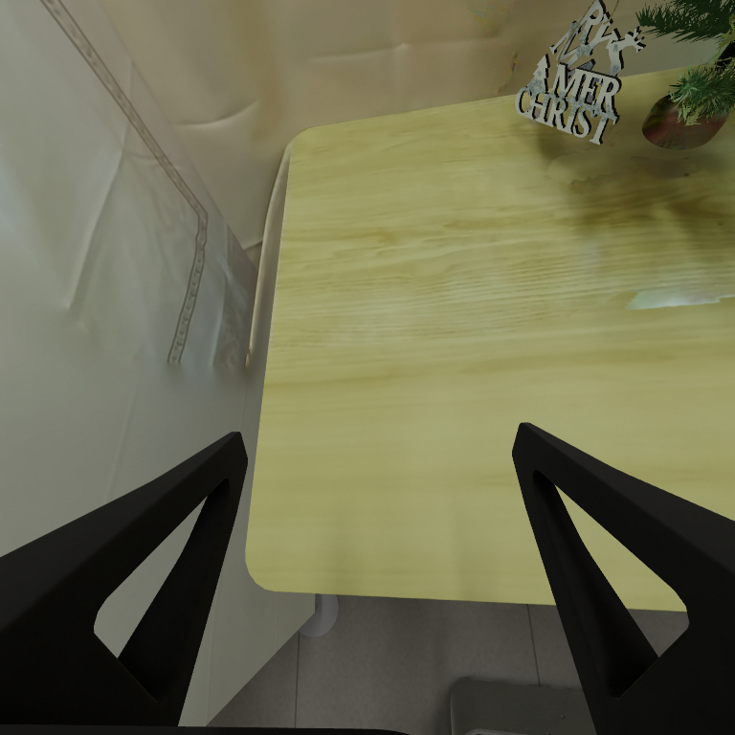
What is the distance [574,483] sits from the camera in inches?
3.18

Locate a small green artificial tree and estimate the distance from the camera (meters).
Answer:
(711, 93), 0.271 meters

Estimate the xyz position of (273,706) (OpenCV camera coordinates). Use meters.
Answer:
(-0.242, 0.873, 0.896)

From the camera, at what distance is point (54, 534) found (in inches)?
2.40

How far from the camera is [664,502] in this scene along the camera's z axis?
0.063 m

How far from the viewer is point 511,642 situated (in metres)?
0.862

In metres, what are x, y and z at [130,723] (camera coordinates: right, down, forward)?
(-0.044, 0.067, 0.065)

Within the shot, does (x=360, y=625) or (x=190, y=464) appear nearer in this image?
(x=190, y=464)

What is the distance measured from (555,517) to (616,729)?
40mm

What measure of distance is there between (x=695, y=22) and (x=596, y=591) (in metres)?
0.492

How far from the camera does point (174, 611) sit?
0.086m

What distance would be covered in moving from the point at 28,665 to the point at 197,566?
0.154 feet

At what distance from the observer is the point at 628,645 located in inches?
3.07

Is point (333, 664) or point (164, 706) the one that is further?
point (333, 664)

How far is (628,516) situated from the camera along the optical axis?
0.213 feet

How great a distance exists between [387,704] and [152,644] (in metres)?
1.097

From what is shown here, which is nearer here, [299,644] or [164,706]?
[164,706]

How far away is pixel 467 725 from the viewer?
65.7 cm
